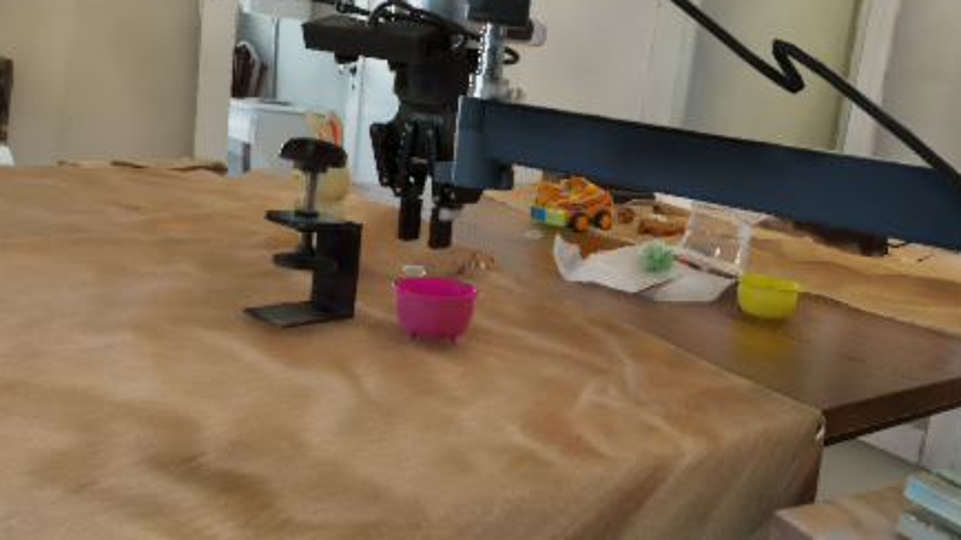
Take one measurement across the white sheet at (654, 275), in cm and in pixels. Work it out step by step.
Actual size ~ 18.0 cm
Opposite edges: (551, 251), (721, 291)
Size in pixels = sqrt((721 - 551)**2 + (291 - 251)**2) = 175 px
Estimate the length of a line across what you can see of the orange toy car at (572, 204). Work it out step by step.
Actual size ~ 11.7 cm
Opposite edges: (529, 204), (612, 204)
Size in pixels = 612 - 529 = 83 px
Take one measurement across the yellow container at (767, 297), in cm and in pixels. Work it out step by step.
Actual size ~ 5.5 cm
Opposite edges: (737, 297), (797, 297)
Size in pixels = 797 - 737 = 60 px
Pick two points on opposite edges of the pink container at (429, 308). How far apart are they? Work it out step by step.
Actual size ~ 5.4 cm
Opposite edges: (394, 307), (473, 311)
Size in pixels = sqrt((473 - 394)**2 + (311 - 307)**2) = 79 px
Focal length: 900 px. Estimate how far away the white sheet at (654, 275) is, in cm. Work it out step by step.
Depth = focal length * actual size / size in pixels = 900 * 18.0 / 175 = 92.6 cm
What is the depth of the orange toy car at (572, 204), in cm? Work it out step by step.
Depth = focal length * actual size / size in pixels = 900 * 11.7 / 83 = 126.9 cm
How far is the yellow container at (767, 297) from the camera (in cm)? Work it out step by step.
Depth = focal length * actual size / size in pixels = 900 * 5.5 / 60 = 82.5 cm
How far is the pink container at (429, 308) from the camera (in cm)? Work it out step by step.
Depth = focal length * actual size / size in pixels = 900 * 5.4 / 79 = 61.5 cm
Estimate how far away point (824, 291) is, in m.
0.988
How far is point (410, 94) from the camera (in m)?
0.748
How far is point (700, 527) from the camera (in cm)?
52.0
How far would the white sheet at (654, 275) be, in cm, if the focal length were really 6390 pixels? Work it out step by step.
Depth = focal length * actual size / size in pixels = 6390 * 18.0 / 175 = 657.3 cm
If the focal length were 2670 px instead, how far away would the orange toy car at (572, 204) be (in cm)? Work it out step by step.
Depth = focal length * actual size / size in pixels = 2670 * 11.7 / 83 = 376.4 cm
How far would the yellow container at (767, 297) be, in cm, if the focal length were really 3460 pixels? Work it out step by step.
Depth = focal length * actual size / size in pixels = 3460 * 5.5 / 60 = 317.2 cm
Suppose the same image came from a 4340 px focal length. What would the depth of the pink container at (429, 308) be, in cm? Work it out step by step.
Depth = focal length * actual size / size in pixels = 4340 * 5.4 / 79 = 296.7 cm
